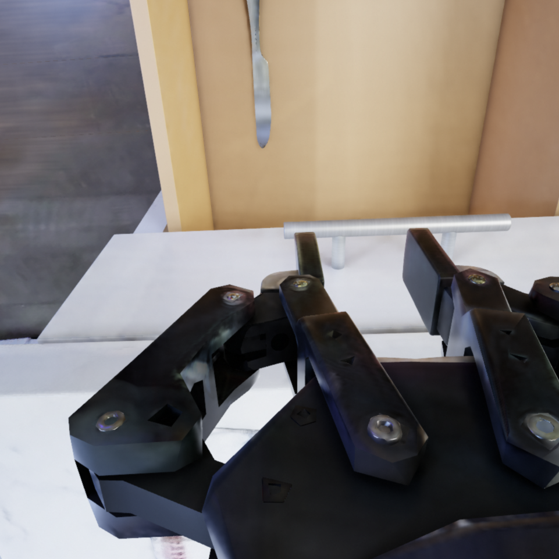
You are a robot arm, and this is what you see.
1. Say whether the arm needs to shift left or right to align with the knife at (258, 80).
Left
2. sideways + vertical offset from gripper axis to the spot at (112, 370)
Left: 4.3 inches, down: 2.8 inches
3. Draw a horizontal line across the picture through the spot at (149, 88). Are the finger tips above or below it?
Below
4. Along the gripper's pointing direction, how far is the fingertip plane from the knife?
17.3 inches
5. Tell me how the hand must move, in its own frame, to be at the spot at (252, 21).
Left: 2.3 inches, up: 3.2 inches, forward: 17.1 inches
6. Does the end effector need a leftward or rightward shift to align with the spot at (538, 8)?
Right
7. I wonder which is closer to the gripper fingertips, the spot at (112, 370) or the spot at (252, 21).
The spot at (112, 370)
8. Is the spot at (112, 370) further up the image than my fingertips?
No
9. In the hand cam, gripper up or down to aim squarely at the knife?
Up
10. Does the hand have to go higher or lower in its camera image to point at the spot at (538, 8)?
Up
